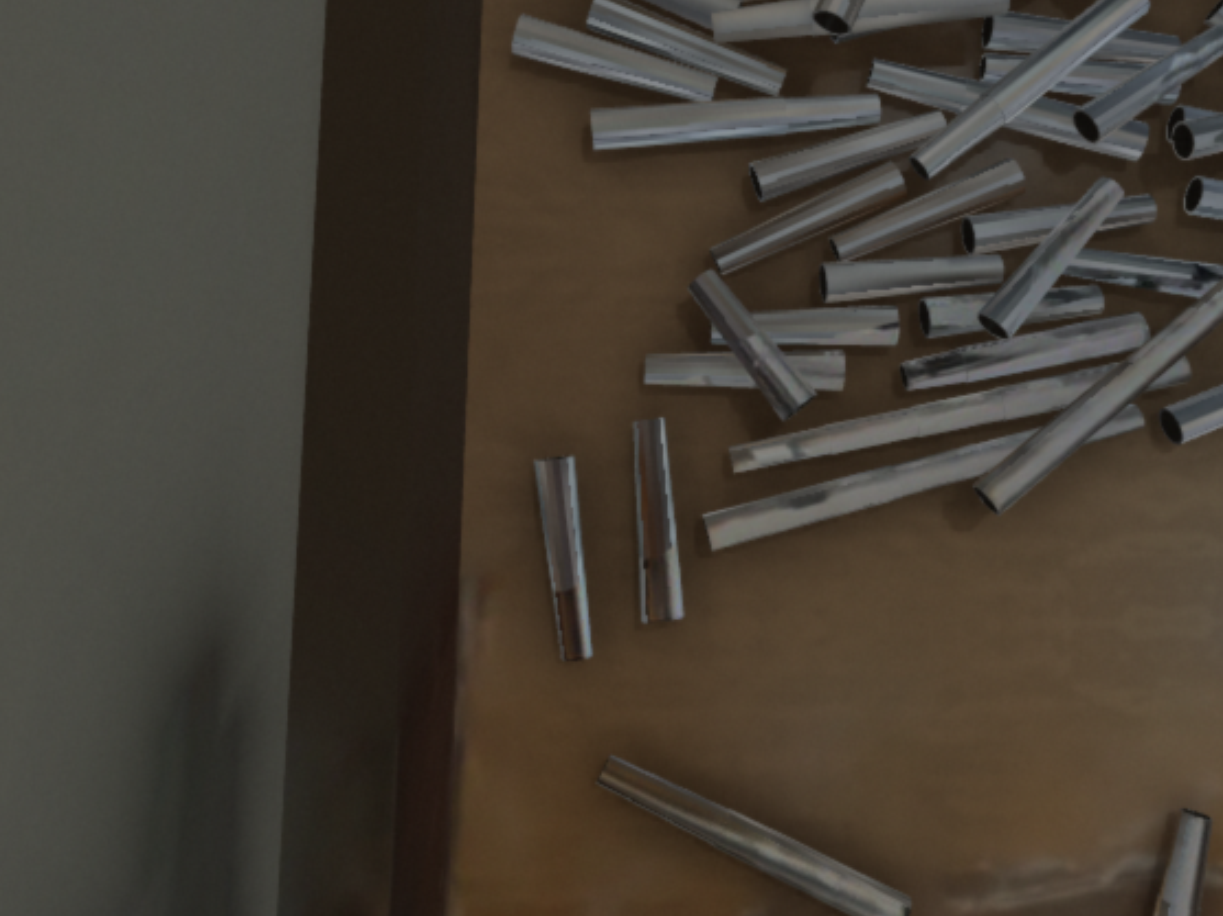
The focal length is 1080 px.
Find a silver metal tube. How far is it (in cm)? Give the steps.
Pixel: (1030, 350)
Edge pixels: (900, 377), (1148, 328)
Size in the image = sqrt((1148 - 900)**2 + (377 - 328)**2) = 253 px
Real size ~ 5.3 cm
Depth = focal length * real size / size in the image = 1080 * 5.3 / 253 = 22.6 cm
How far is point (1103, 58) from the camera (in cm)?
23.4
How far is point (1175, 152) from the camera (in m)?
0.228
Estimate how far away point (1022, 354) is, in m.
0.220
